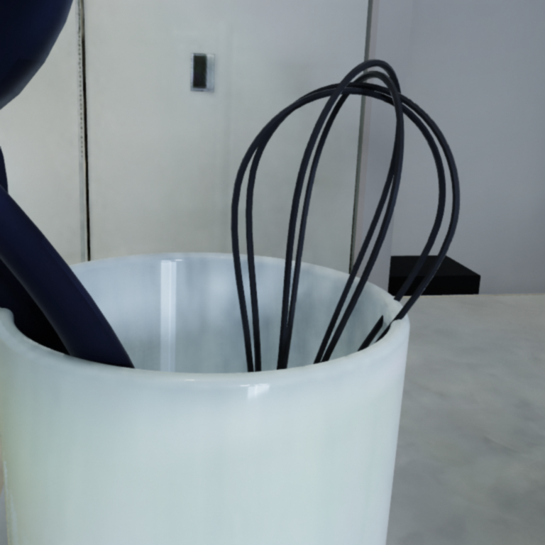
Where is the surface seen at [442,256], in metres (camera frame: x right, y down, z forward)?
(0.047, -0.004, 0.213)

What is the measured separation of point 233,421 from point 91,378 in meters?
0.034

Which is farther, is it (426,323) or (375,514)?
(426,323)

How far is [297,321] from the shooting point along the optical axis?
0.282 m

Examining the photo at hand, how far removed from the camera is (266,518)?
0.187 meters

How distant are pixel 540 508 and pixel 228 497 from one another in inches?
13.65

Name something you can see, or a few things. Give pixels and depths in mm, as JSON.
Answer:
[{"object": "black whisk", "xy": [397, 158], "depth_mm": 192}]

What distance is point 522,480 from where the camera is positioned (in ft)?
1.641

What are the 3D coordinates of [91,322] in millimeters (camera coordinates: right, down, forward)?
(-41, 11, 175)

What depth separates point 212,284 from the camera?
287 mm

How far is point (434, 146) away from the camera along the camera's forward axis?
8.91 inches

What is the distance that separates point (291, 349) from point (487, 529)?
0.757 feet

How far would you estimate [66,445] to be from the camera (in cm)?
18.5

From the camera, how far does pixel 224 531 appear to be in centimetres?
18.5

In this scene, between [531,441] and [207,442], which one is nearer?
[207,442]

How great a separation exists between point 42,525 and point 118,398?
1.93 inches

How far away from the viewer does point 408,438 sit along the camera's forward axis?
0.549 m

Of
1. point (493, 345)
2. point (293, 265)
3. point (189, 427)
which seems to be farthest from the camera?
point (493, 345)
